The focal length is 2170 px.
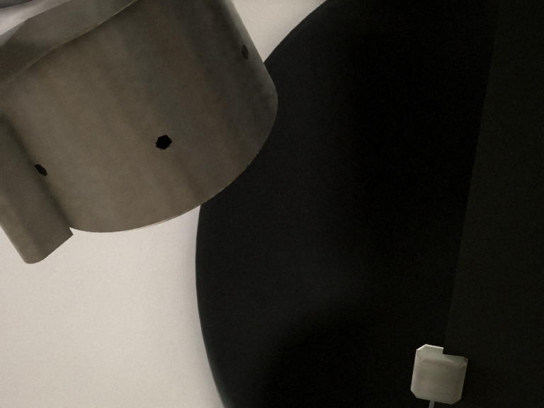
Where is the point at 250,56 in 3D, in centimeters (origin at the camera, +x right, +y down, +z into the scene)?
(-0.5, -3.3, 48.0)

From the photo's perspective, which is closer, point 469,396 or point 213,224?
point 469,396

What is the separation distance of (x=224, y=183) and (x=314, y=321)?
0.307 feet

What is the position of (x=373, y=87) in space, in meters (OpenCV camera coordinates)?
(0.028, -0.032, 0.597)

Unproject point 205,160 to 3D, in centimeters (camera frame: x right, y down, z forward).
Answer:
(-1.4, -0.9, 47.0)

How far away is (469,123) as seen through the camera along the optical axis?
1.929 feet

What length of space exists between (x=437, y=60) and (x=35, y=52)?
0.616ft

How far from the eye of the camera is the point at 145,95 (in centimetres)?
45.6

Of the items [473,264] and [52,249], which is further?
[52,249]

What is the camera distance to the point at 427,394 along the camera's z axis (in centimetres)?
25.6

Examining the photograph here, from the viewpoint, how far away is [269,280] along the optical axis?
56.7 centimetres

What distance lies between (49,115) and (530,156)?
0.26 m

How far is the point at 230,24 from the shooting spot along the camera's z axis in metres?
0.47

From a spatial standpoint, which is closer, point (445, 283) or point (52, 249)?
point (52, 249)

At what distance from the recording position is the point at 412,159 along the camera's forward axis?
582mm

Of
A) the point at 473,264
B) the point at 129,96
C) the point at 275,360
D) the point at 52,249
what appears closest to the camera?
the point at 473,264

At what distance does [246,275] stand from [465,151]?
6.9 centimetres

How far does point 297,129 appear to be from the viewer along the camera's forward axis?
0.59m

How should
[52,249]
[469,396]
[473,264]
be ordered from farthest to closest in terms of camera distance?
[52,249] > [469,396] > [473,264]

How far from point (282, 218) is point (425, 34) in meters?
0.07

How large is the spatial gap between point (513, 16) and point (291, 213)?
38.4 centimetres

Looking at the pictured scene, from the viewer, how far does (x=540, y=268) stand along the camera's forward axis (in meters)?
0.23

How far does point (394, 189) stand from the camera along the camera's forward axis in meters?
0.58
